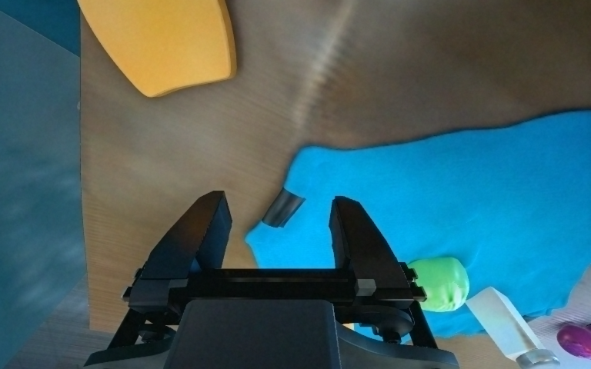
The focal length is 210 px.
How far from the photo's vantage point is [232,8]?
3.77 inches

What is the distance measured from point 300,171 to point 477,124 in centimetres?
10.9

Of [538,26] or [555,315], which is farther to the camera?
[555,315]

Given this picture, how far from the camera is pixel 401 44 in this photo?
105 mm

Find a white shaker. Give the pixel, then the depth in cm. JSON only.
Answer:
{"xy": [506, 324], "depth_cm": 19.8}

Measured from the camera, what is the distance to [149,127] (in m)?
0.12

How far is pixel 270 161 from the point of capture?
0.14m

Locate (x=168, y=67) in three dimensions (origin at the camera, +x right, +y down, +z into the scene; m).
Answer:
(-0.058, -0.054, 0.098)

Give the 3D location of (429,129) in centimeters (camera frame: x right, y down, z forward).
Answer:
(8.0, -3.3, 12.9)

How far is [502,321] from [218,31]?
1.042ft

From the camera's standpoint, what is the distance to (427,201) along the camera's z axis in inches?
6.16

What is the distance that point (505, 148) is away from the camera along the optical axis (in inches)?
5.29

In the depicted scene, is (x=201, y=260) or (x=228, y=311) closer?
(x=228, y=311)

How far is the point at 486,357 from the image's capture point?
34.3cm

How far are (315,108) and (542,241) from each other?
0.23m

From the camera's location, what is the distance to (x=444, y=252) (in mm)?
189

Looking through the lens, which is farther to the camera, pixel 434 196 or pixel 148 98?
pixel 434 196

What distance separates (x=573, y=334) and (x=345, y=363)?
41.3 cm
